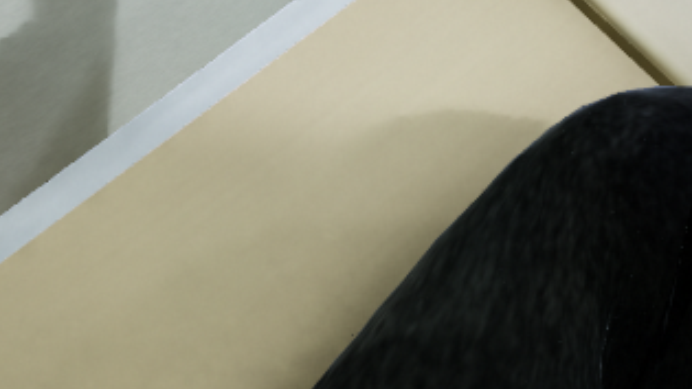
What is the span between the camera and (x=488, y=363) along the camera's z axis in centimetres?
15.6

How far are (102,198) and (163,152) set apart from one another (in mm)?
12

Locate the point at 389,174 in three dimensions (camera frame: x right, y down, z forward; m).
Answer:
(0.007, -0.003, 0.201)

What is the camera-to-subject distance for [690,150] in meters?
0.16

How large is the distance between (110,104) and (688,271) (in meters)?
0.31

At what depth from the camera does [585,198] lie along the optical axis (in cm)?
15.6

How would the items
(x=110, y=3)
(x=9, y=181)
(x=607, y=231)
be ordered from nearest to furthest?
(x=607, y=231) → (x=110, y=3) → (x=9, y=181)

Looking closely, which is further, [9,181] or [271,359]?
[9,181]

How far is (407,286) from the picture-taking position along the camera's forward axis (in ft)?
0.55

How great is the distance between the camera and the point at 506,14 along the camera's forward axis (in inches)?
8.30

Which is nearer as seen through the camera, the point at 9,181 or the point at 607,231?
the point at 607,231

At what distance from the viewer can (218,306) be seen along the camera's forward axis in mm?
195

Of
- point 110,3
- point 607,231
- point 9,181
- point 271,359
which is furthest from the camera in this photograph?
point 9,181

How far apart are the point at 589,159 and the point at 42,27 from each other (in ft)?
0.86

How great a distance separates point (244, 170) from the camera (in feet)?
0.67

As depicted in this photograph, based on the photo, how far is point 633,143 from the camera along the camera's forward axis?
0.16m

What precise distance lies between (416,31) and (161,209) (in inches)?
1.92

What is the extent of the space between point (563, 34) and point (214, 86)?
2.18 inches

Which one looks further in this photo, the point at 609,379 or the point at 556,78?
the point at 556,78

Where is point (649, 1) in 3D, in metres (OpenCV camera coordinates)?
(0.047, -0.030, 0.207)

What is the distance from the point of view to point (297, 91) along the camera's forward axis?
208mm

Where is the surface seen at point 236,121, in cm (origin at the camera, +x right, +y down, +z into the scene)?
(-1.7, -1.1, 20.6)

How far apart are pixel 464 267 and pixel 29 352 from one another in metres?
0.07
